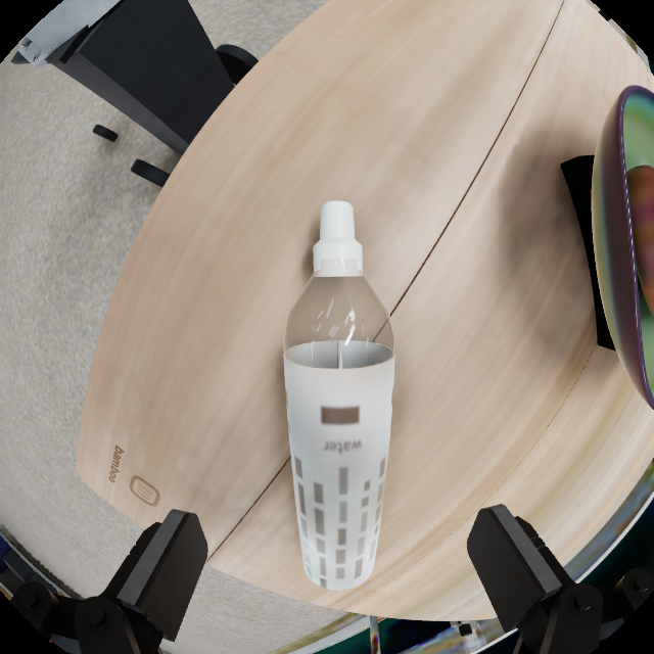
Pick the farther one: point (270, 151) or the white patterned container @ (337, 411).
Point (270, 151).
I'd like the distance from the camera to point (154, 418). In inches, please.
Roughly 6.4 in.
Tell me how far it is between point (442, 337) and the white patterned container @ (337, 411). In inches, please.
Roughly 3.1 in.
I'd like to know which is nearer the camera: point (220, 79) or point (57, 445).
Point (220, 79).
please estimate depth for point (442, 337)
In inches, please.
Roughly 5.9 in.
